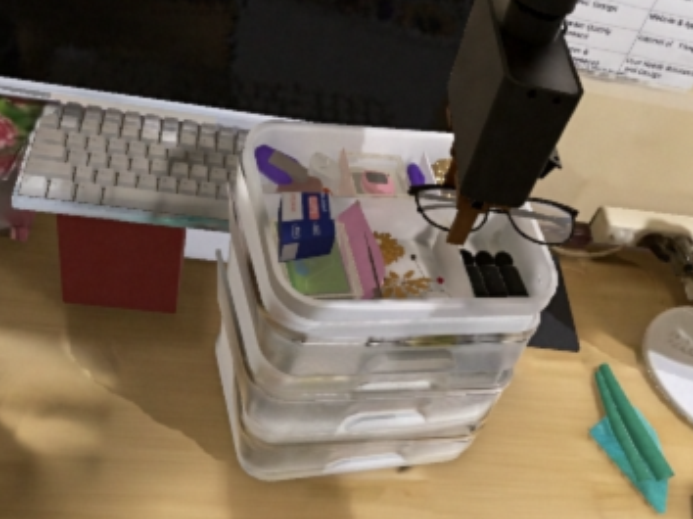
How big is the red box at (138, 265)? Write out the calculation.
Physical size ≈ 11.7 cm
Edge pixels: (58, 257), (182, 270)
Size in pixels = √((182 - 58)² + (270 - 257)²) = 125 px
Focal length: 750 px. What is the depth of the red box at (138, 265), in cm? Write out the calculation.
Depth = focal length × physical size / size in pixels = 750 × 11.7 / 125 = 70.2 cm
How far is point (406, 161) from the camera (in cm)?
71.0
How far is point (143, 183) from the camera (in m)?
0.710
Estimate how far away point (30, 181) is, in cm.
67.4
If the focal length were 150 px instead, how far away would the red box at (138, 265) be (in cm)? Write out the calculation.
Depth = focal length × physical size / size in pixels = 150 × 11.7 / 125 = 14.0 cm
